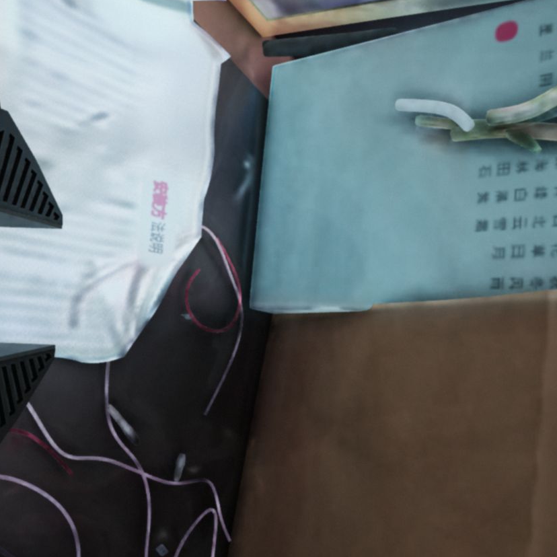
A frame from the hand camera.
If I want the fingers aimed exactly at the surface at (351,35), how do I shift them without going forward? (Unit: cm) Answer: 11.0 centimeters to the right, 14.3 centimeters up
Is the gripper going to be short of the surface at (359,447) even after moving 5 centimeters in the direction it points? Answer: Yes
How should I move — left/right, up/down — so the gripper aims at the surface at (359,447)? (Unit: cm) Answer: 11.0 centimeters to the right, 7.2 centimeters down
Distance from the jaw tips to the surface at (89,179) along the approach axis? (Unit: cm) Answer: 6.4 centimeters
For the surface at (89,179), give the up-or-down offset from the gripper's boresight in the wrist image. (Unit: cm) Answer: 4.4 centimeters up
